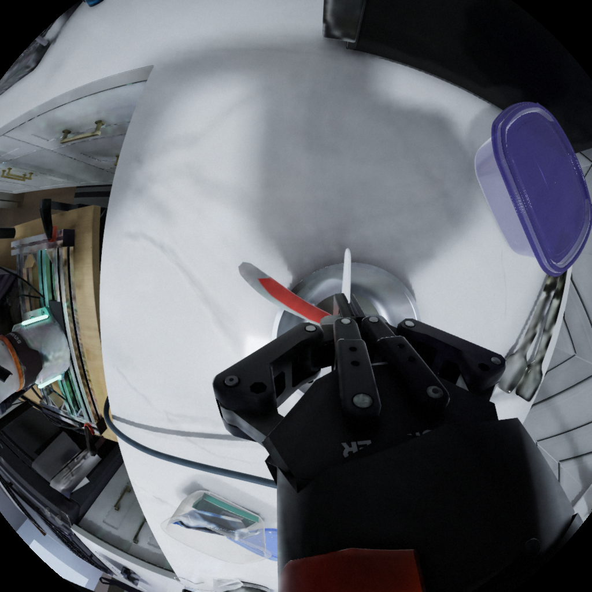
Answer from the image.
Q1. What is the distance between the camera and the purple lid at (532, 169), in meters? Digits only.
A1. 0.143

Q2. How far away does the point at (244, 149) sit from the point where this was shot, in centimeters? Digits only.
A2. 20.5

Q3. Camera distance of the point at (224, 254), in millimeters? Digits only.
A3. 222

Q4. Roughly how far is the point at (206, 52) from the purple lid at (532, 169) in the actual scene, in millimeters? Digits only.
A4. 369

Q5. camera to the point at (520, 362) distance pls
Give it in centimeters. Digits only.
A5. 21.0

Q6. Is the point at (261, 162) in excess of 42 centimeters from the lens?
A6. no

